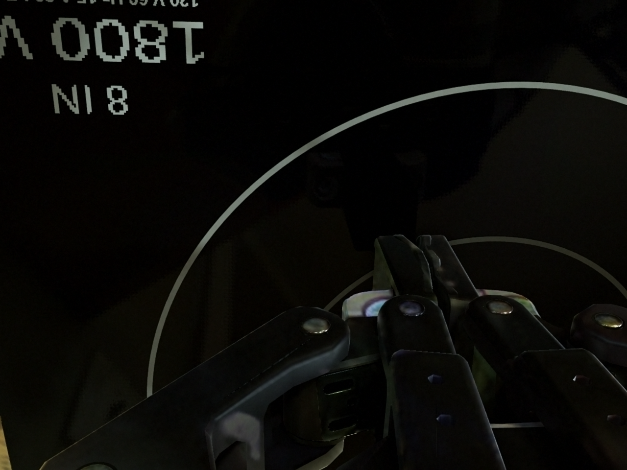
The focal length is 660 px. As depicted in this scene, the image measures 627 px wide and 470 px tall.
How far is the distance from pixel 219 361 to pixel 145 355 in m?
0.094

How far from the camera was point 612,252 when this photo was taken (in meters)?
0.190

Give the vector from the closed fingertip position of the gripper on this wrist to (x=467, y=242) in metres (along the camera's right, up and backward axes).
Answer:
(0.018, 0.007, -0.014)

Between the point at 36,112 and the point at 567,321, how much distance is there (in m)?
0.159

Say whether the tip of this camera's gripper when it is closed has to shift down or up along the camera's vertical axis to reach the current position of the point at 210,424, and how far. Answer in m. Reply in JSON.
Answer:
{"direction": "down", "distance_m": 0.017}

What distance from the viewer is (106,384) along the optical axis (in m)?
0.195

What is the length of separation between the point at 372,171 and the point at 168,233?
0.186 ft

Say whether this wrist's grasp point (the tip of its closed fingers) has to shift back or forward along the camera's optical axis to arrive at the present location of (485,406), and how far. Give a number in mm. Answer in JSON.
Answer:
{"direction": "back", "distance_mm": 43}

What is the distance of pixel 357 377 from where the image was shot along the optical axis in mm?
116

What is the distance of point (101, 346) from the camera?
18.9 centimetres

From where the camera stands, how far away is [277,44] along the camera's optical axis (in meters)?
0.156

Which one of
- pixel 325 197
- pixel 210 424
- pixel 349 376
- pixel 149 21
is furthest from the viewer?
pixel 325 197

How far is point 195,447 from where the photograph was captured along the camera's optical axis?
0.086 metres

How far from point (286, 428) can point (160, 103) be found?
84 mm

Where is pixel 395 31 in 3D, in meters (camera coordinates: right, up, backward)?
(0.020, 0.049, -0.157)

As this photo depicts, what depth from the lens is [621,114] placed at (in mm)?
171

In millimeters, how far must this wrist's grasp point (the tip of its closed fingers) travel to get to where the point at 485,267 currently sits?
31

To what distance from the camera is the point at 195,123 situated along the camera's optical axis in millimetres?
163

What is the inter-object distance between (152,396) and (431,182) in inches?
4.08

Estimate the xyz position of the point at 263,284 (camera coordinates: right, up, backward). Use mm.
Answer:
(-14, -14, -185)

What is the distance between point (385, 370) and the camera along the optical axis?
11.0 centimetres

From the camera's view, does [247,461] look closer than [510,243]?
Yes

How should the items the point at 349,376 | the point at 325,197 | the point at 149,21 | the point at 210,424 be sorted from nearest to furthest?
the point at 210,424, the point at 349,376, the point at 149,21, the point at 325,197

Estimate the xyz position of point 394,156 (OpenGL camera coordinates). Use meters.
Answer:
(0.021, 0.020, -0.171)

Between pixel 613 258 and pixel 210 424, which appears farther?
pixel 613 258

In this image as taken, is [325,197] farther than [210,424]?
Yes

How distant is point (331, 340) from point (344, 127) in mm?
70
